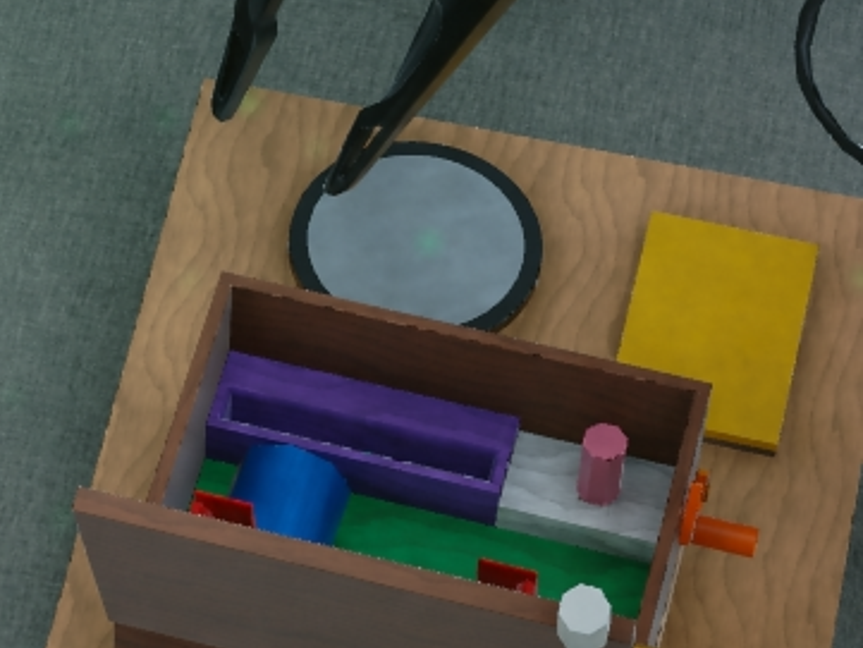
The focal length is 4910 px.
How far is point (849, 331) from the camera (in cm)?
137.8
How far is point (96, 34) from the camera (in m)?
1.552
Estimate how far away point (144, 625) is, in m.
1.231
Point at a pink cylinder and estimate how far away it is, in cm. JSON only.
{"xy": [608, 465], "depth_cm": 127.9}
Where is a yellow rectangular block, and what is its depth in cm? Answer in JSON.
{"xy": [692, 316], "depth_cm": 137.3}
